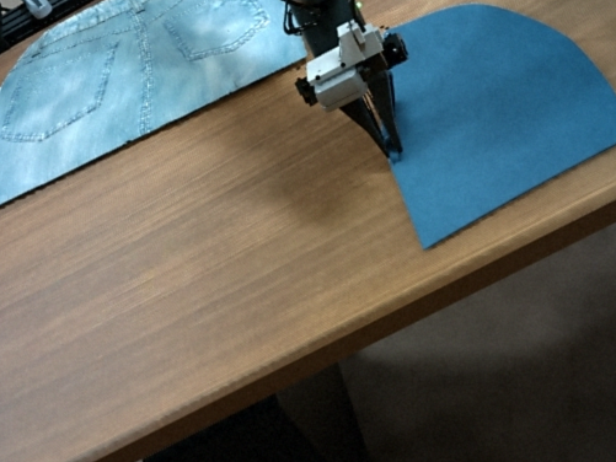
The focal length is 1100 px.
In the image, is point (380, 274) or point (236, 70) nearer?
point (380, 274)

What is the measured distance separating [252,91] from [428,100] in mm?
229

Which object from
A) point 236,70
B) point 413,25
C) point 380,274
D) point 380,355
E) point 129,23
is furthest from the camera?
point 380,355

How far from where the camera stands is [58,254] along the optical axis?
116.2cm

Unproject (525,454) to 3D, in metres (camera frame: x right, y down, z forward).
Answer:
(0.321, 0.329, 1.625)

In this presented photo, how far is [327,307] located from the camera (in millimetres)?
948

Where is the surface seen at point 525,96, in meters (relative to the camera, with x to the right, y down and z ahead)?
(0.198, -0.123, 1.003)

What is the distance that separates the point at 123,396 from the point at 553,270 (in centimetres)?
101.4

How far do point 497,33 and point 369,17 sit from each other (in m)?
0.172

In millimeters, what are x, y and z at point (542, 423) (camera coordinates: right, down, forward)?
(351, 288, 1646)

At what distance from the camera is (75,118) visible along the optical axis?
1280 millimetres

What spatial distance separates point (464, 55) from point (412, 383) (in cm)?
83.3

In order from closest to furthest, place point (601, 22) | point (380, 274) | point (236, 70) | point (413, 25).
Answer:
point (380, 274), point (601, 22), point (413, 25), point (236, 70)

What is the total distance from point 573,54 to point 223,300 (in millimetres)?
393

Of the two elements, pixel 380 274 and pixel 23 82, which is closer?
pixel 380 274

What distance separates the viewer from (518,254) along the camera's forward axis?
2.969 ft

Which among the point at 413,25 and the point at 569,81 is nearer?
the point at 569,81

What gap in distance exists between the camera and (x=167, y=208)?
1.133 meters

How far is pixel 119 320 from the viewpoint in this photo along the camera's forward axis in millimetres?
1053

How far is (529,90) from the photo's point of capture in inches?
39.60

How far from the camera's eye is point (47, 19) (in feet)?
4.916

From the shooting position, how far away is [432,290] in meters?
0.910

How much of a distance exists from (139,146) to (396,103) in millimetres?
314
